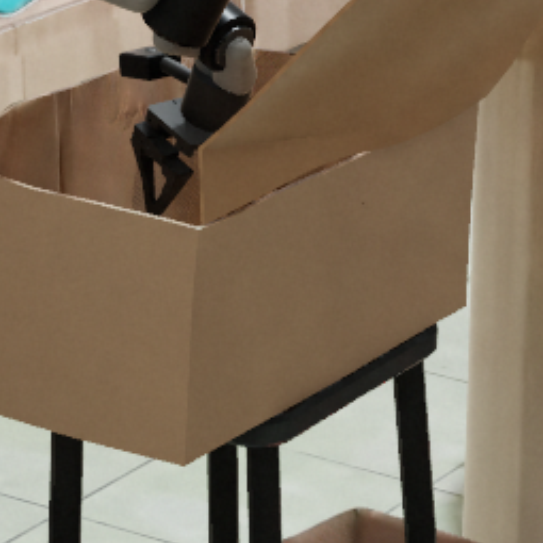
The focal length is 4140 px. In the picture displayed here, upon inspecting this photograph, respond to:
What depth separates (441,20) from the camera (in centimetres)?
350.4

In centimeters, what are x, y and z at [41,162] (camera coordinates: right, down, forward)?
(-20.7, -9.8, 373.0)

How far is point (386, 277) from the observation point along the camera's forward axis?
3.70 m

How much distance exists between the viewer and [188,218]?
395.1 cm

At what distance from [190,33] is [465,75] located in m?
0.28

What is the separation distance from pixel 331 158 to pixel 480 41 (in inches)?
7.54

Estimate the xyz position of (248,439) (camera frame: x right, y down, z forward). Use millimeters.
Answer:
(-20, 146, 3590)

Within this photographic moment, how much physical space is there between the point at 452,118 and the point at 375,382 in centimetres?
24.7

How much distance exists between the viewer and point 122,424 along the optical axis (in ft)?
11.49

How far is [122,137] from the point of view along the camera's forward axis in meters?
3.83

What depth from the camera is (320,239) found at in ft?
11.73

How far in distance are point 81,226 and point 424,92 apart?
36.2 centimetres

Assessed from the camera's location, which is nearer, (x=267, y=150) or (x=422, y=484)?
(x=267, y=150)

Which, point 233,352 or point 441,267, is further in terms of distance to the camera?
point 441,267

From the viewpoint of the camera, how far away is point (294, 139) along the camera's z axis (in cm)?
350.5

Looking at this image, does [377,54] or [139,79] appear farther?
[139,79]

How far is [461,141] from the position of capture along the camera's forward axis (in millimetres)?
3761

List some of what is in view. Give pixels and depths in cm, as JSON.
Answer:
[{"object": "big cardboard box", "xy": [311, 243], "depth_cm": 356.4}]
